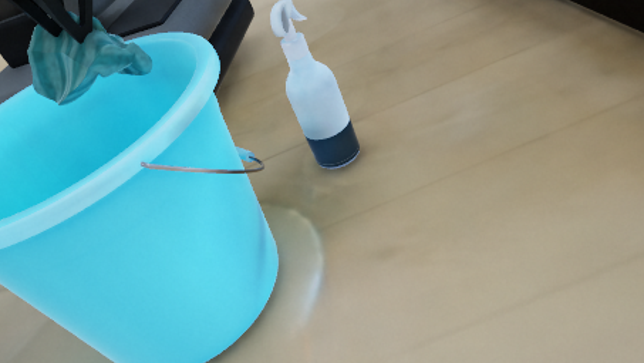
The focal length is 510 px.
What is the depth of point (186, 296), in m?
0.485
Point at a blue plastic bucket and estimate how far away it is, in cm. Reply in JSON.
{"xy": [167, 184], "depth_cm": 42.6}
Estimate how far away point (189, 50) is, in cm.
52.8
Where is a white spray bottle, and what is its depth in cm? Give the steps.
Pixel: (309, 90)
Endpoints: (298, 119), (343, 101)
Size in pixels = sqrt((343 - 298)**2 + (119 - 101)**2) = 48 px
True size ~ 6.6 cm
Depth = focal length * true size / size in pixels = 510 * 6.6 / 48 = 70.1 cm
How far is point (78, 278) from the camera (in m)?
0.425
